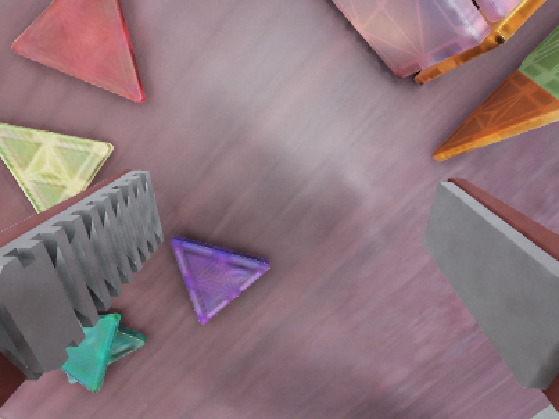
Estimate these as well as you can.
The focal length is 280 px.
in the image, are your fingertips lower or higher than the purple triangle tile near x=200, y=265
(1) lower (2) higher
(2)
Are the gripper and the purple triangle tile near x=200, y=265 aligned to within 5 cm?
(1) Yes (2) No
(2)
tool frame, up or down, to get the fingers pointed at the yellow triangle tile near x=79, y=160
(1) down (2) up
(1)
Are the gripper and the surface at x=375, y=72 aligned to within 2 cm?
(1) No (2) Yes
(1)
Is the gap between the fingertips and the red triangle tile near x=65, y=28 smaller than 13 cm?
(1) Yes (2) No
(2)
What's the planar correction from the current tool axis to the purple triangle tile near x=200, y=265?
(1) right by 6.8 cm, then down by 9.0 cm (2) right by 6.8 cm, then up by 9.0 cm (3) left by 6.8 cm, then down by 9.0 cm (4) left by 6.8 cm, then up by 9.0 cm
(3)
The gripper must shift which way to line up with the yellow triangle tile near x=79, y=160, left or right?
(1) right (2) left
(2)
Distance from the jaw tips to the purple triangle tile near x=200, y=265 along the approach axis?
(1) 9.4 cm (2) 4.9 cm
(1)
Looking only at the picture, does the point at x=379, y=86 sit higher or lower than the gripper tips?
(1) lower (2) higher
(2)
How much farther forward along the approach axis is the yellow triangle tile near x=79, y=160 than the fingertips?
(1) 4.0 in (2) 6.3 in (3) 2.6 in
(1)
